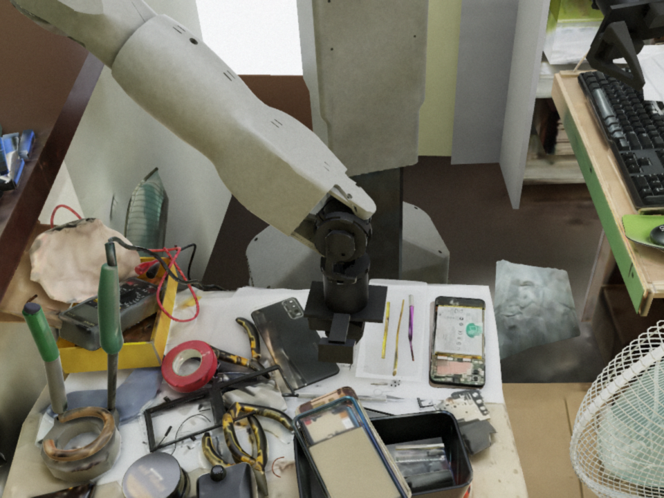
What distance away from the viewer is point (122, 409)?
37.12 inches

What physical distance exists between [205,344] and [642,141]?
836mm

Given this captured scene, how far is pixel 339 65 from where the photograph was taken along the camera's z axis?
3.701 feet

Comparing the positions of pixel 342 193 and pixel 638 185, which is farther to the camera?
pixel 638 185

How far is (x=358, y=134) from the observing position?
1.220 m

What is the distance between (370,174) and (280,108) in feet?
4.493

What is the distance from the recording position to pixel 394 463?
2.623ft

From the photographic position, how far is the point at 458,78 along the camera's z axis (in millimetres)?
2404

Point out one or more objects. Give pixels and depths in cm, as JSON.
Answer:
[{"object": "yellow black pliers", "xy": [243, 321], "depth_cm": 104.9}, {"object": "thick ring", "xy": [107, 441], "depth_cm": 88.2}]

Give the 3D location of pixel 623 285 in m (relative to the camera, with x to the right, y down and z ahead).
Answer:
(0.792, 0.099, 1.909)

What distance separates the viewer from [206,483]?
81.0 cm

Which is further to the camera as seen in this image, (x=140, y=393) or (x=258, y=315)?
(x=258, y=315)

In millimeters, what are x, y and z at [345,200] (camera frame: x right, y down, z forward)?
(15, -55, 810)

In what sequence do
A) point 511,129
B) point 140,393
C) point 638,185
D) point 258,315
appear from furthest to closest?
1. point 511,129
2. point 638,185
3. point 258,315
4. point 140,393

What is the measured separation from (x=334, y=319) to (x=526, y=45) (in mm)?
1575

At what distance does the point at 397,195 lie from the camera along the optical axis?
1349mm

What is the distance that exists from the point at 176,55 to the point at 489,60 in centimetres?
177.3

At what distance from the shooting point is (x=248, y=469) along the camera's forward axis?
82.2cm
